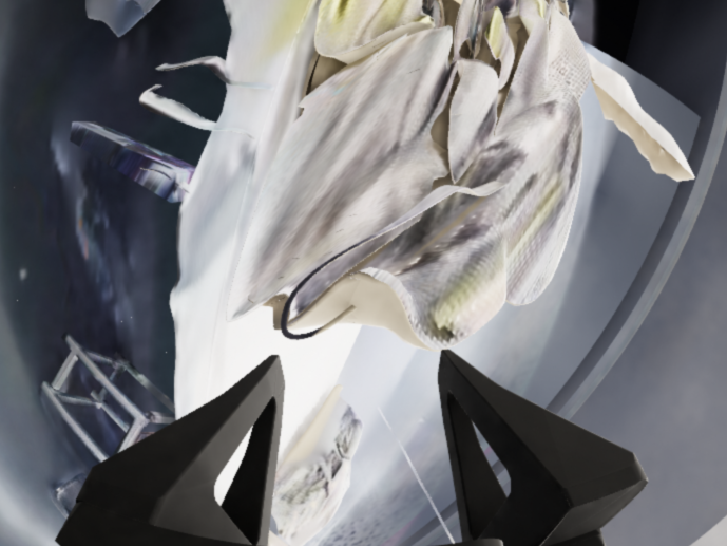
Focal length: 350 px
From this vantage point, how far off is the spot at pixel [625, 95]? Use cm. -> 28.5 centimeters
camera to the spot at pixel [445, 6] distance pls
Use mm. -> 321 millimeters
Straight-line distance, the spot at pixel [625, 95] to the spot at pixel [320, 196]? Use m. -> 0.377 meters
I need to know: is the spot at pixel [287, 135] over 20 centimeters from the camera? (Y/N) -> Y
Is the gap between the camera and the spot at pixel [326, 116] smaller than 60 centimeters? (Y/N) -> Y
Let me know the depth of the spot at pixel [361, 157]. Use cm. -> 30.7 centimeters
